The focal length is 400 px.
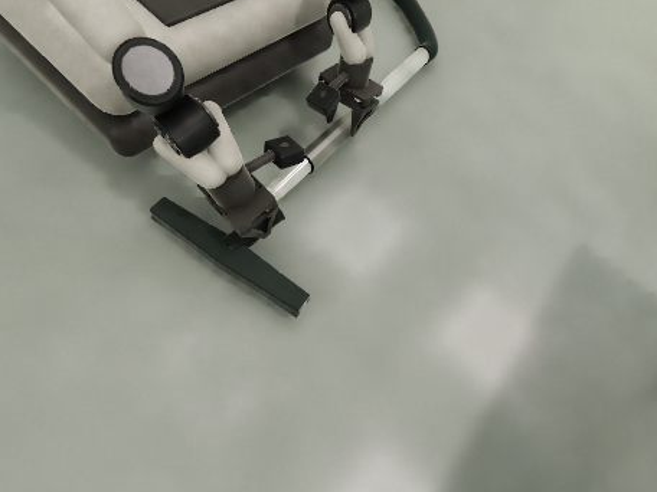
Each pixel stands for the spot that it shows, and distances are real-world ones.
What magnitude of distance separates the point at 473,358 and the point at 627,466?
11.45 inches

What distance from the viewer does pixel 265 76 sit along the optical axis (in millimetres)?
744

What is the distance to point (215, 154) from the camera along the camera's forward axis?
477mm

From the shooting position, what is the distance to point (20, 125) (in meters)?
0.71

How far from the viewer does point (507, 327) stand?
0.68 m

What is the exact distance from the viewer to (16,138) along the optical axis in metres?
0.69

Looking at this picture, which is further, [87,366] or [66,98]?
[66,98]

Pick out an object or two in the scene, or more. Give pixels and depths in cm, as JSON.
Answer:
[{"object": "black floor nozzle", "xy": [205, 239], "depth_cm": 59.6}]

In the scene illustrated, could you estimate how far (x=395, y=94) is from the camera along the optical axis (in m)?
0.90

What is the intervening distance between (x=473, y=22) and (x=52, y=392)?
122.5cm

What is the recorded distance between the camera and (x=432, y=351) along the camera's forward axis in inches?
24.96

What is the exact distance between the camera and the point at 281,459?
530mm

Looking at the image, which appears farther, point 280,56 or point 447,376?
point 280,56

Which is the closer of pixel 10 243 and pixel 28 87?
pixel 10 243

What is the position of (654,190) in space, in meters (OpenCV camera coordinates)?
(0.763, -0.128, 0.900)

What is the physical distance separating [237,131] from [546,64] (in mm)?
847

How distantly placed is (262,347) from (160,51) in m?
0.40

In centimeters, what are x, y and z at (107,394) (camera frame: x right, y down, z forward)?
(-29.4, 20.0, 53.5)
